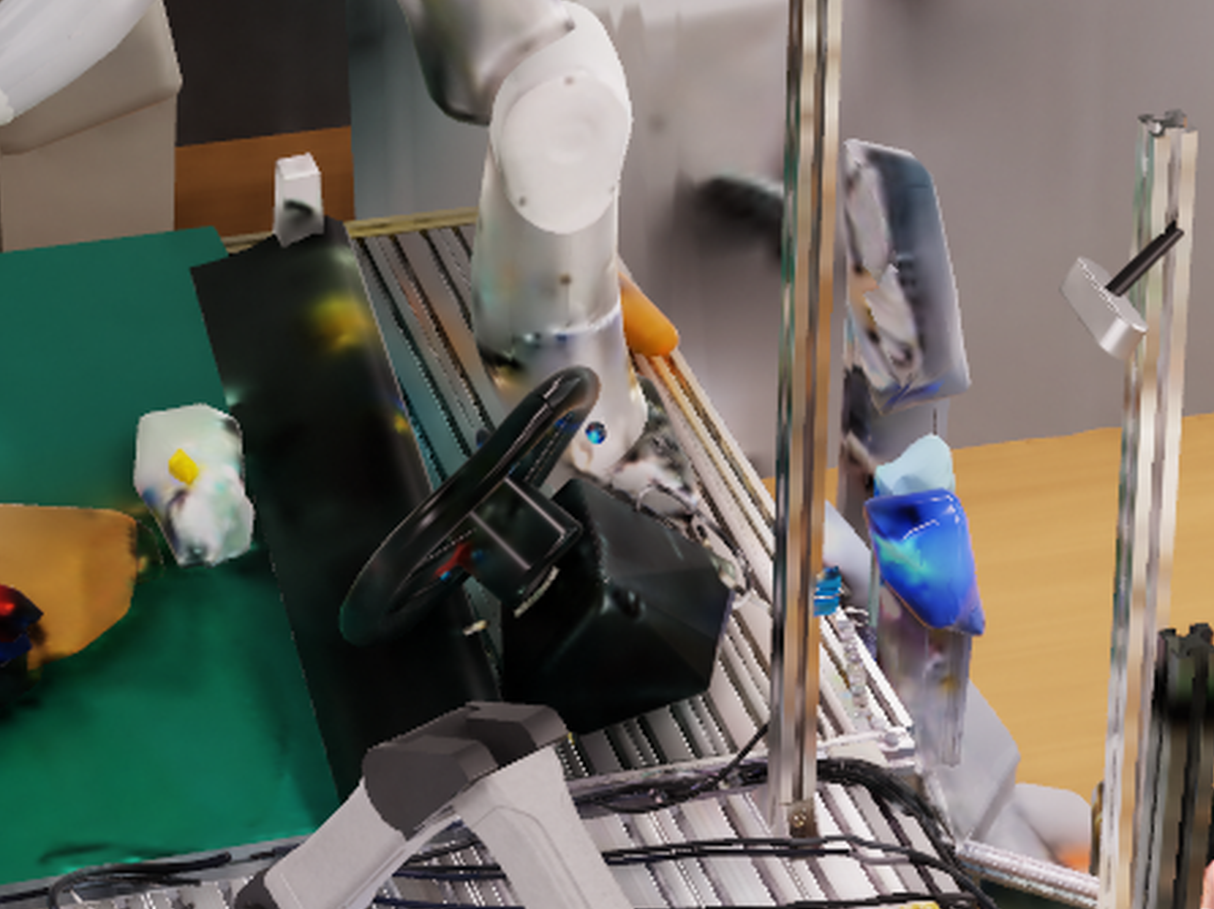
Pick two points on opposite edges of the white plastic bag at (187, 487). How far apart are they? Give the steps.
Real size ≈ 9.2 cm
Edges: (136, 487), (244, 487)
Size in pixels = 244 − 136 = 108 px
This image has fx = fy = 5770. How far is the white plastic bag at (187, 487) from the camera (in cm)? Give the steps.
Depth = focal length × real size ÷ size in pixels = 5770 × 9.2 ÷ 108 = 491.5 cm
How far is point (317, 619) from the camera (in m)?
4.750
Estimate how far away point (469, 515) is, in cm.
460.3
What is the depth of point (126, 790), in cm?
454.4
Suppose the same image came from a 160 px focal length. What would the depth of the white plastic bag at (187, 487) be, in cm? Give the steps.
Depth = focal length × real size ÷ size in pixels = 160 × 9.2 ÷ 108 = 13.6 cm
